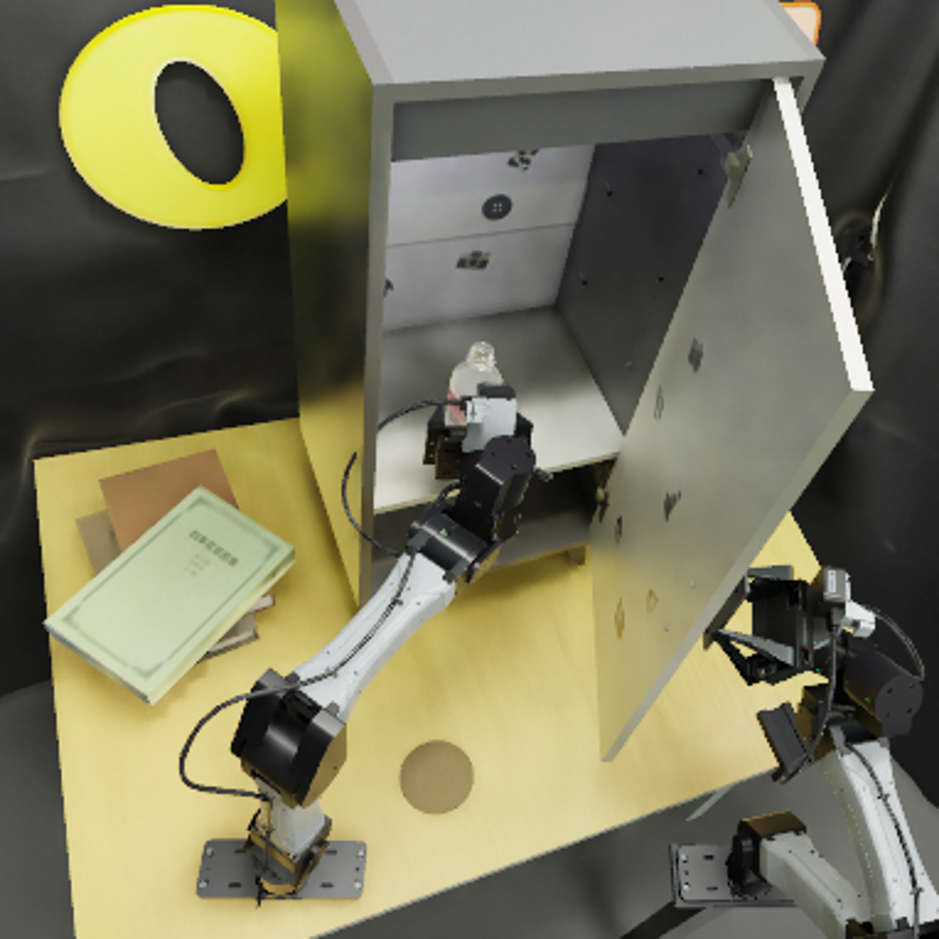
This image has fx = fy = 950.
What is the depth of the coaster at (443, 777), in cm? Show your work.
Real size ≈ 9.9 cm
Edges: (436, 739), (436, 813)
Size in the image = 813 − 739 = 74 px
Depth = focal length × real size / size in the image = 950 × 9.9 / 74 = 127.1 cm
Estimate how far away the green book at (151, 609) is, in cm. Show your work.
Real size ≈ 27.0 cm
Edges: (96, 665), (245, 516)
Size in the image = √((245 − 96)² + (665 − 516)²) = 211 px
Depth = focal length × real size / size in the image = 950 × 27.0 / 211 = 121.6 cm
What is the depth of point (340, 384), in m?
1.05
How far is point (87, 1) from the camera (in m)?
1.01
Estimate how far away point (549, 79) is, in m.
0.72
